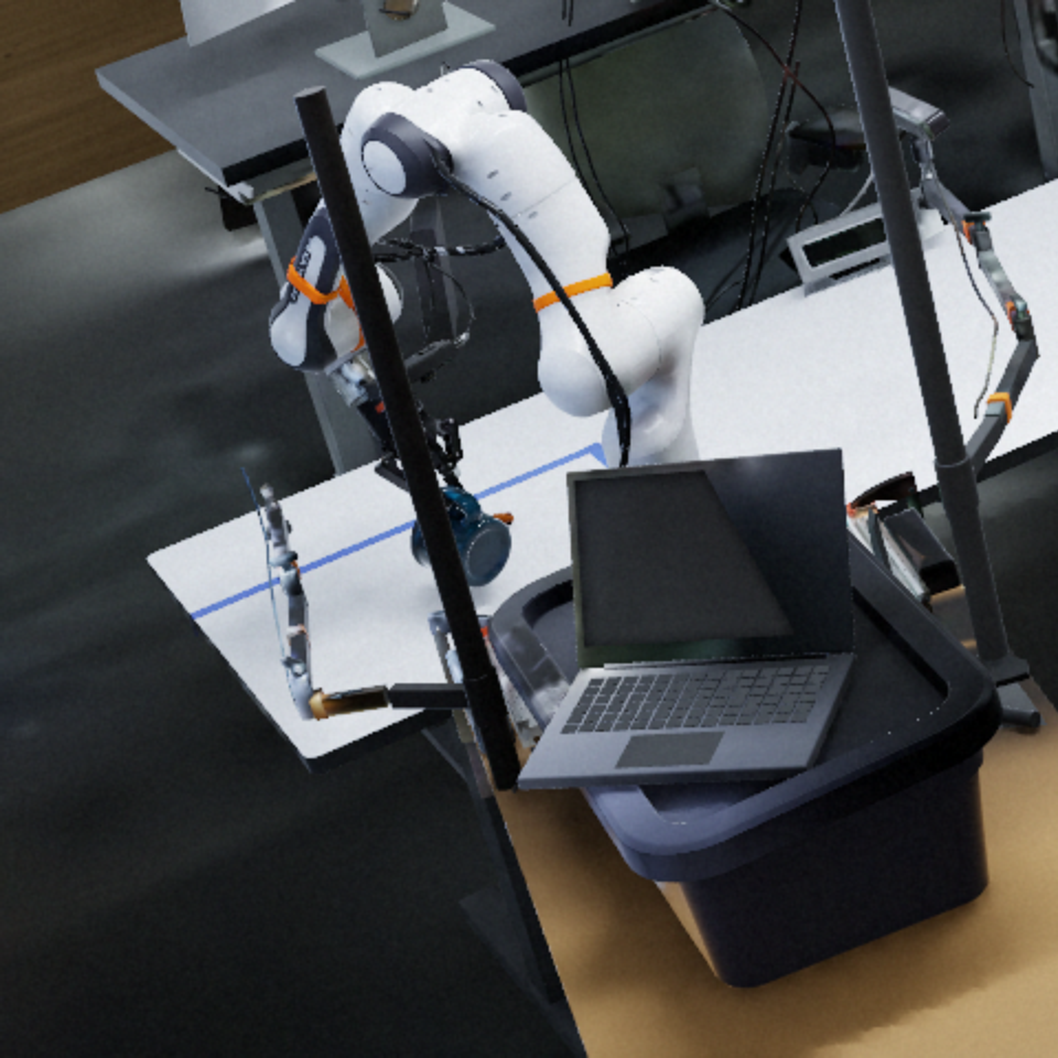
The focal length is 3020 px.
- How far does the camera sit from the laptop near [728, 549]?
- approximately 10.3 ft
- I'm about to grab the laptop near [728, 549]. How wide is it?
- approximately 1.0 ft
